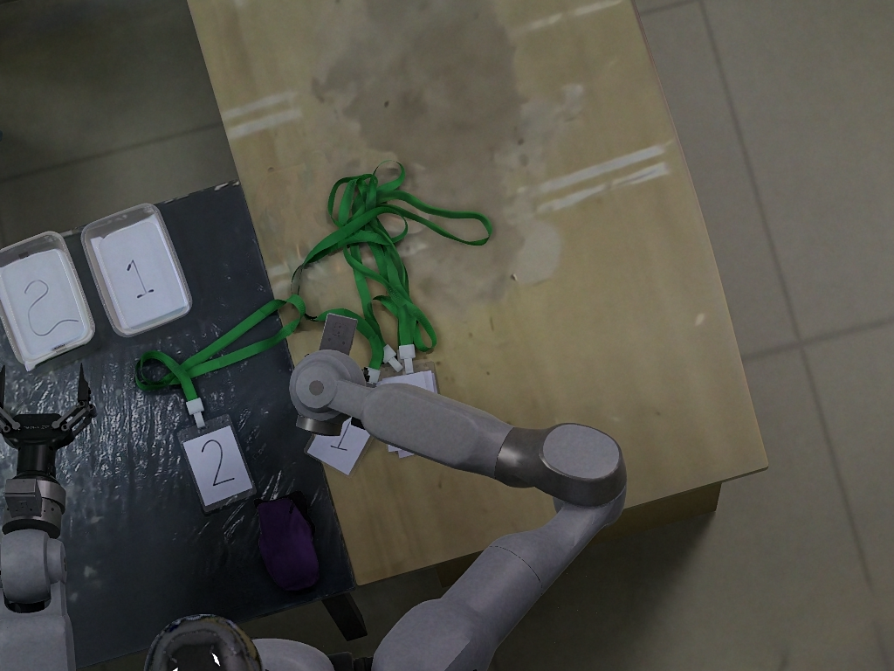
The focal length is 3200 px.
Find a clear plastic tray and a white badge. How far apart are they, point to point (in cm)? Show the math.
Clear plastic tray: pixel (130, 261), depth: about 445.7 cm
White badge: pixel (214, 457), depth: about 439.1 cm
Offset in the image plane: about 29.6 cm
Depth offset = 445.7 - 439.1 = 6.6 cm
Total distance = sqrt(offset in the image plane^2 + depth offset^2) = sqrt(29.6^2 + 6.6^2) = 30.3 cm
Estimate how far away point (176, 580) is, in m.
4.359
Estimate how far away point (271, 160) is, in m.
4.481
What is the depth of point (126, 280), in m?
4.452
